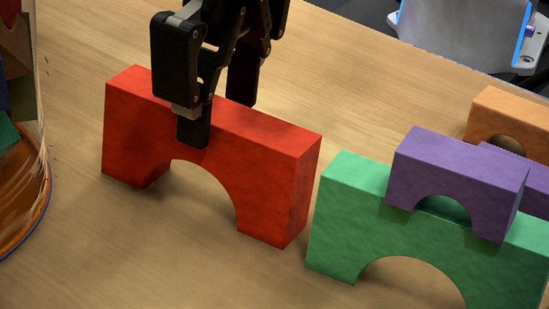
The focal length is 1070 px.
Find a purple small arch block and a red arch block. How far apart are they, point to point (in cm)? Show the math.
Purple small arch block: pixel (497, 179), depth ~ 61.7 cm
Red arch block: pixel (138, 137), depth ~ 73.6 cm
Difference across the image ~ 22.3 cm
Depth difference = 73.6 - 61.7 = 11.9 cm
Total distance = sqrt(difference across the image**2 + depth difference**2) = sqrt(22.3**2 + 11.9**2) = 25.3 cm
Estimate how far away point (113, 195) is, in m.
0.748
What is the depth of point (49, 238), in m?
0.698
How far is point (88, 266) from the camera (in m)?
0.679
